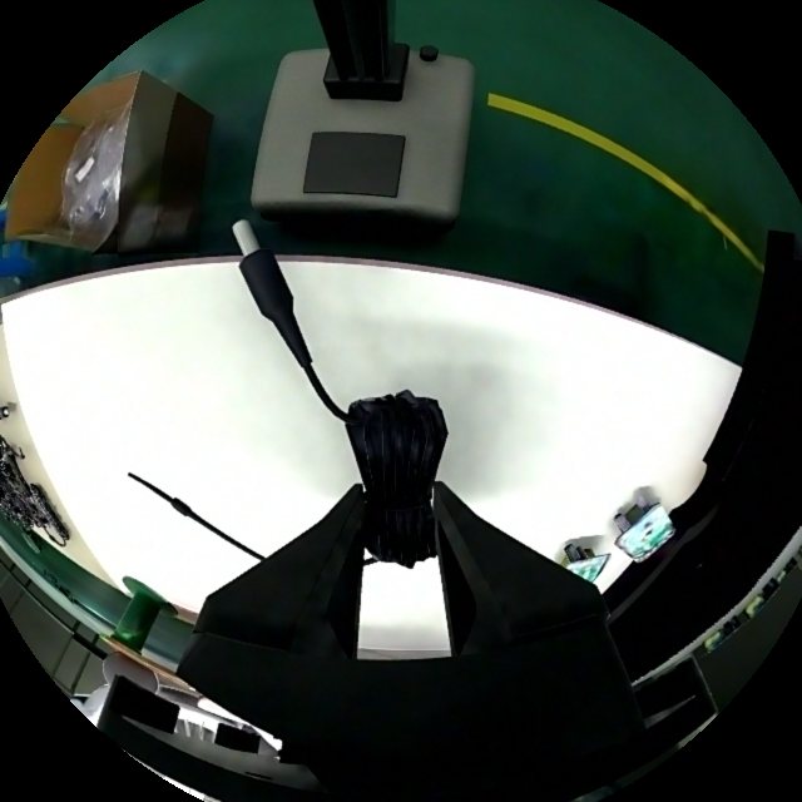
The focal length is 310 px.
- how much do we translate the arm in the plane at right angles to the fingers to target the long black slab at x=746, y=387
Give it in centimetres.
- 23.2 centimetres right; 4.2 centimetres up
- In gripper-forward terms, how far away is the long black slab at x=746, y=387 from the tips? Give it in centimetres.
- about 1.0 centimetres
